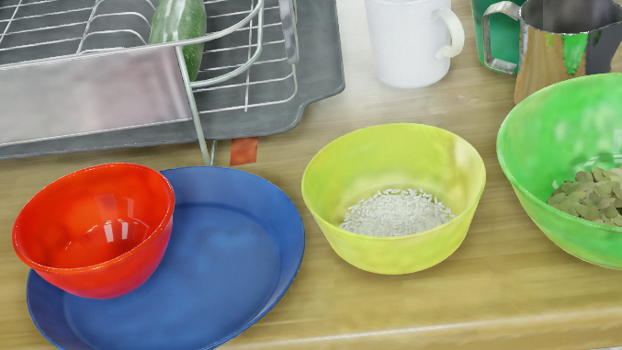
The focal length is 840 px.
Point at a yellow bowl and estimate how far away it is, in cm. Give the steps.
Location: (440, 149)
Edges: (308, 162), (469, 225)
Span in the image = √((469 - 308)² + (225 - 162)²) = 173 px
True span ≈ 11.8 cm
Distance from the camera = focal length × true span / span in the image = 840 × 11.8 / 173 = 57.3 cm
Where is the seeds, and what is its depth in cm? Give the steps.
Location: (584, 184)
Edges: (553, 192), (594, 182)
Span in the image = √((594 - 553)² + (192 - 182)²) = 42 px
True span ≈ 2.7 cm
Distance from the camera = focal length × true span / span in the image = 840 × 2.7 / 42 = 54.0 cm
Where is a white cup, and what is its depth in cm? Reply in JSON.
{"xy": [421, 57], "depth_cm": 68.1}
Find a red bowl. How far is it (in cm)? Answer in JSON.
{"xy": [127, 227], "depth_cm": 59.9}
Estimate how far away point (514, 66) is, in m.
0.654
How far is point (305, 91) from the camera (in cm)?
68.5
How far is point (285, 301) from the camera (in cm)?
53.9
